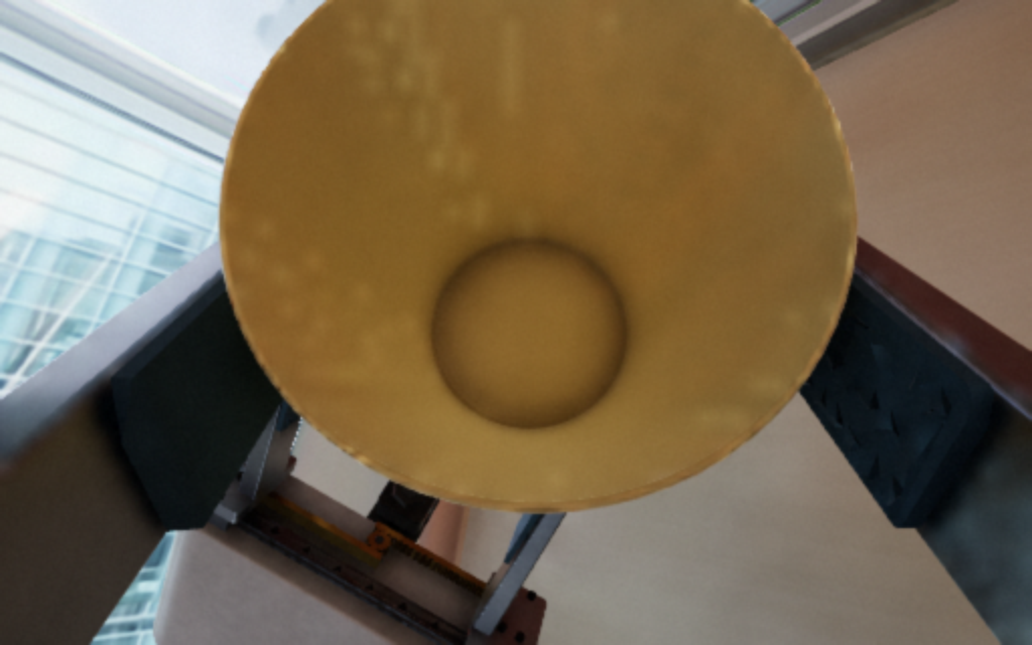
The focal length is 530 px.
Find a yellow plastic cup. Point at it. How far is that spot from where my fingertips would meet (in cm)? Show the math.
Where the fingertips would meet: pixel (533, 249), depth ≈ 9.6 cm
Yellow plastic cup: pixel (637, 311), depth ≈ 13.2 cm
Forward = object depth − fingertip depth = 13.2 − 9.6 = 3.6 cm
Right of the fingertips ≈ 2.7 cm
Down from the fingertips ≈ 1.0 cm
Total distance = √(forward² + right² + down²) = √(3.6² + 2.7² + 1.0²) = 4.6 cm
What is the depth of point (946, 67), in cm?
43.4
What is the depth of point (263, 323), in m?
0.063
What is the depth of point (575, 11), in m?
0.083
